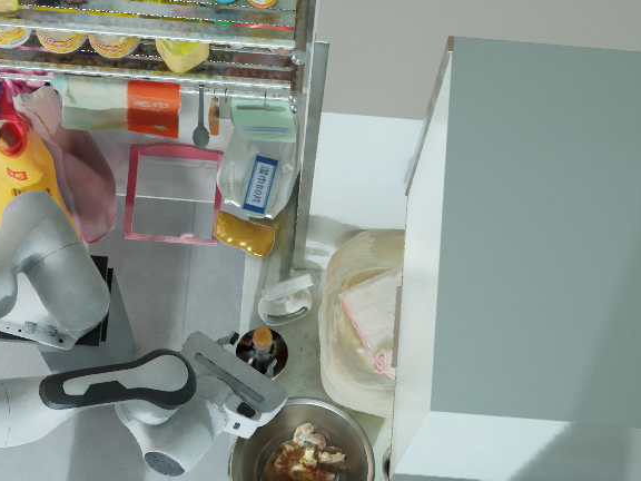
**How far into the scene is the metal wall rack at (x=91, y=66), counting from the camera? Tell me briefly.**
Roughly 3.33 meters from the viewpoint.

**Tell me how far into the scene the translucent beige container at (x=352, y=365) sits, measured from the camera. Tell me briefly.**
About 3.40 meters.

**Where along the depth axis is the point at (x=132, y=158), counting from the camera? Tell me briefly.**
4.22 meters from the camera.

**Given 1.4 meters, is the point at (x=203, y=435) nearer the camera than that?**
no

